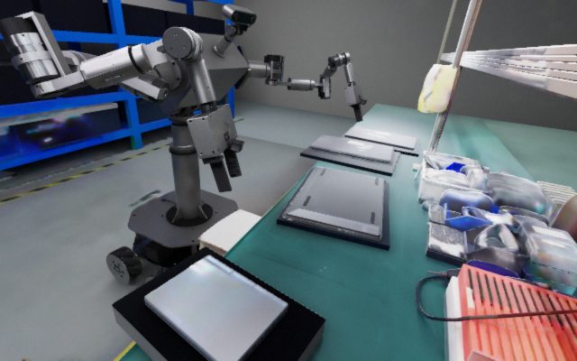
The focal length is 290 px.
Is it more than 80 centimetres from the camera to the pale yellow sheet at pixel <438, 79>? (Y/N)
Y
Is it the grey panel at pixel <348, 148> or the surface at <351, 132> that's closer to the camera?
grey panel at pixel <348, 148>
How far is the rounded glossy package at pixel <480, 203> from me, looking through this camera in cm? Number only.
85.0
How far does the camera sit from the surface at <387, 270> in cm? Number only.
67.9
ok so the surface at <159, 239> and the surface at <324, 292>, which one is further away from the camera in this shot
surface at <159, 239>
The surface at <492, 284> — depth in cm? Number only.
52.7
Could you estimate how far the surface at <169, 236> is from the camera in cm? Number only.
142.2
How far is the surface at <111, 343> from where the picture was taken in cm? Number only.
123.7
